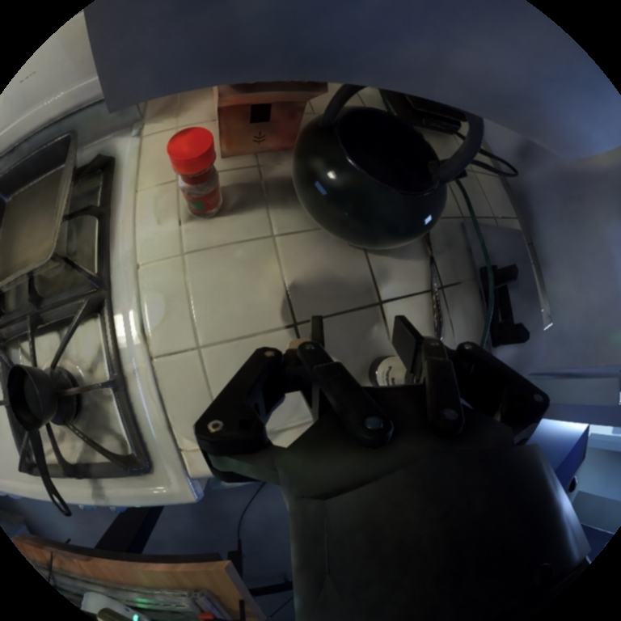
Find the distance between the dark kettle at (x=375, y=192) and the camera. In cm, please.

23.2 centimetres

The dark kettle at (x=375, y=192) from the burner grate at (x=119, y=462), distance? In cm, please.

40.0 centimetres

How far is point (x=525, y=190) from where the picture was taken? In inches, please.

16.3 inches

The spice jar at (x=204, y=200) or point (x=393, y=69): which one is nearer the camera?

point (x=393, y=69)

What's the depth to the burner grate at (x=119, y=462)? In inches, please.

7.9 inches

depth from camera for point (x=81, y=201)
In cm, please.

28.2 centimetres

